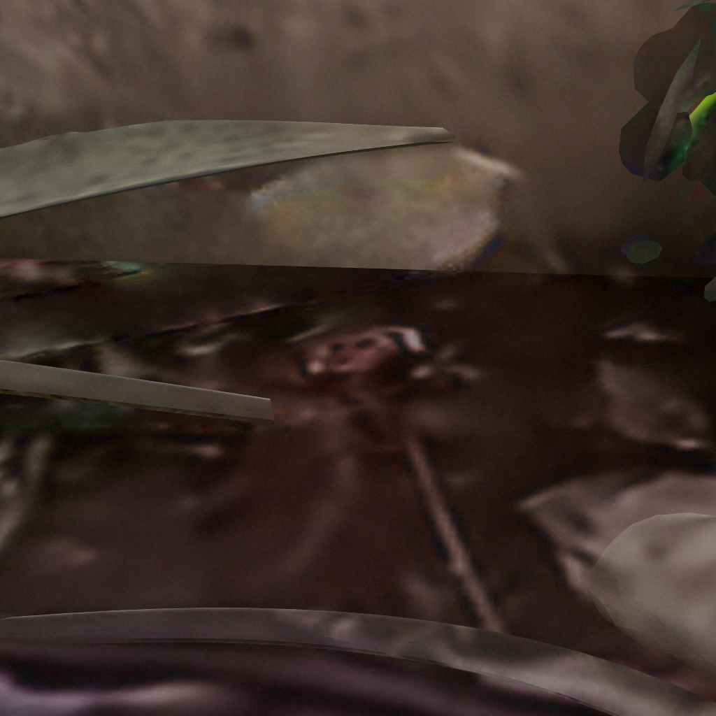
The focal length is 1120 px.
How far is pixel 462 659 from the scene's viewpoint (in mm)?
346

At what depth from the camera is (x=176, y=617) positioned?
14.44 inches

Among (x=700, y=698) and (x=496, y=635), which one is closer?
(x=700, y=698)

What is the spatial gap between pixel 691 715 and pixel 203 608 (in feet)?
0.51

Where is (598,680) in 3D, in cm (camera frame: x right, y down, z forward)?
(7.2, 9.7, 33.6)

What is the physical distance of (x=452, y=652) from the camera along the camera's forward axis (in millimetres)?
348

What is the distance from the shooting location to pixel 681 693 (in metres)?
0.33

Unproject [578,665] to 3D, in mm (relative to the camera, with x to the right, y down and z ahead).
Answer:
(67, 94, 342)

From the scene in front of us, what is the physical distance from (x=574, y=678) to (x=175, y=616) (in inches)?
5.08

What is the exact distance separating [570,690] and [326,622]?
79mm

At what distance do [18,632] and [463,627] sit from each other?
5.75 inches

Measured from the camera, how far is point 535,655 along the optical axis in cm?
34.5

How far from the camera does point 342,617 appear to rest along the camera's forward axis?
0.36m

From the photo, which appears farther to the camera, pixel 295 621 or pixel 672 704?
pixel 295 621

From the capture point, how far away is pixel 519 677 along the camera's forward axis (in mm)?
340

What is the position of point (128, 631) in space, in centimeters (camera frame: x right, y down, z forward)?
(-7.5, 8.9, 36.5)

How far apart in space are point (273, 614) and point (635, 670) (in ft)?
0.38

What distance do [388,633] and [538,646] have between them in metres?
0.05

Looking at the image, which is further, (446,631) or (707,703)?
(446,631)

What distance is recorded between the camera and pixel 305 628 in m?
0.36

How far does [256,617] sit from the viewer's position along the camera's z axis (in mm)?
364
